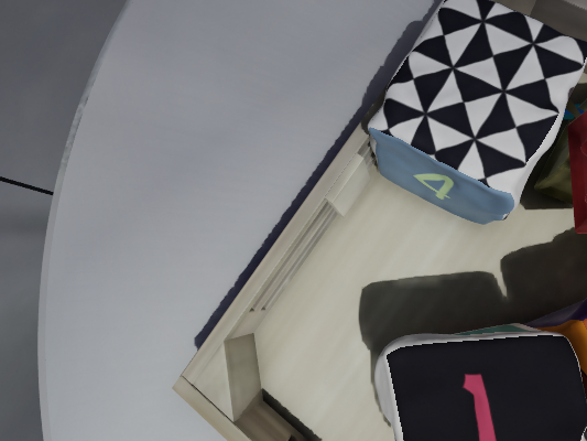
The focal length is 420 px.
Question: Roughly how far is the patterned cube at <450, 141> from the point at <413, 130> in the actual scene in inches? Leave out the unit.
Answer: 0.7

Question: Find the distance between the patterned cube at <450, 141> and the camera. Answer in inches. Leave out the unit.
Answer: 7.4

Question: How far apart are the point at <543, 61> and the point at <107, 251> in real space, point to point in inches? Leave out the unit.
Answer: 11.8

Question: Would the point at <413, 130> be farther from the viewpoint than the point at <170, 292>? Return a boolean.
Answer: False

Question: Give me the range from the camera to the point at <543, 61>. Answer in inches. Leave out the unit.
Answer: 7.3

